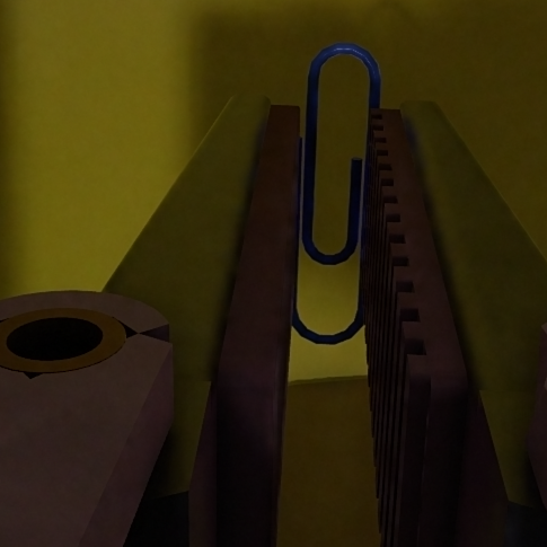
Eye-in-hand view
The z-distance from the camera to the blue paper clip at (x=354, y=225) is 4.4 inches.
The point at (x=505, y=176) is at a depth of 6.1 inches.
The range from the camera to the point at (x=121, y=418) is 1.6 inches.
The estimated depth of the point at (x=202, y=393) from the camera is 2.0 inches.
